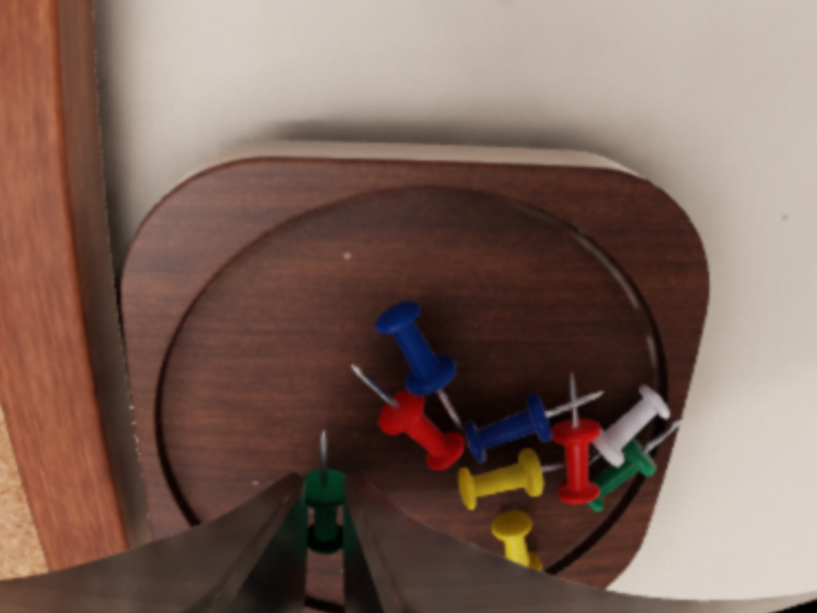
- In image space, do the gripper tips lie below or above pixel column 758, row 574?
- In the picture, the gripper tips are above pixel column 758, row 574.
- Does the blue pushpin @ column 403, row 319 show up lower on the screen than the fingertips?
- No.
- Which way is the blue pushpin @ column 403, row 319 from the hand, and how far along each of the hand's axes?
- The move that takes the tool tip to the blue pushpin @ column 403, row 319, in its own frame, is 0.011 m right, 0.030 m up and 0.006 m forward.
